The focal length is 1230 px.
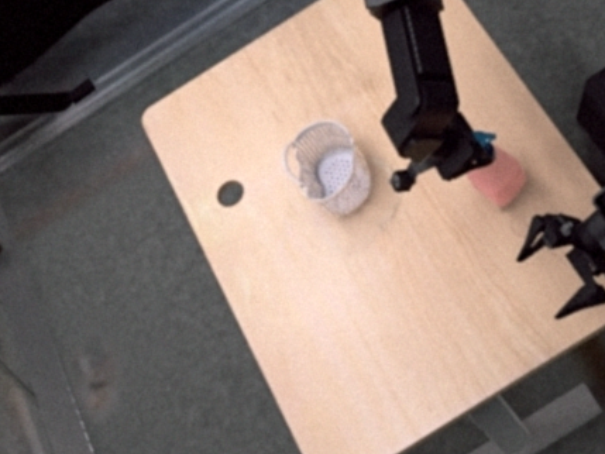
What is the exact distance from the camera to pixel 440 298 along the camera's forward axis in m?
1.91

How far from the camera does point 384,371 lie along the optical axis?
189.2 centimetres

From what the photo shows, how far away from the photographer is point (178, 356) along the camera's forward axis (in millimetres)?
2743

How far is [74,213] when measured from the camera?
300.1 centimetres

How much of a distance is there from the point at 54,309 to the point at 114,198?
29.7 cm

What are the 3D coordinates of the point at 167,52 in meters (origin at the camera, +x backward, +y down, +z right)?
(-3.070, -0.434, -0.337)

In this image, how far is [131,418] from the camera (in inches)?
107.26

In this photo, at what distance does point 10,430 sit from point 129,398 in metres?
0.29

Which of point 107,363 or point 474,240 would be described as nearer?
point 474,240

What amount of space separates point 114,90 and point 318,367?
1.37 meters

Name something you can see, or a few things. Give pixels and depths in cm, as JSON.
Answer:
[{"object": "white basket", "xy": [327, 203], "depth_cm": 204.0}, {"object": "pink pump bottle", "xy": [506, 171], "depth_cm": 185.4}]

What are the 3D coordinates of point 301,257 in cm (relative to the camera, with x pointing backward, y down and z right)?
(-202.2, 4.9, -0.2)

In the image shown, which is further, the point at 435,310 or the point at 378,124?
the point at 378,124

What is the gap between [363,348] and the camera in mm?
1919

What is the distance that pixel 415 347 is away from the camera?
6.196ft

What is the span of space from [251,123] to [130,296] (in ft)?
2.71

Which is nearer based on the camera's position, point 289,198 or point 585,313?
point 585,313

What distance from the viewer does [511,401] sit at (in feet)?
7.98
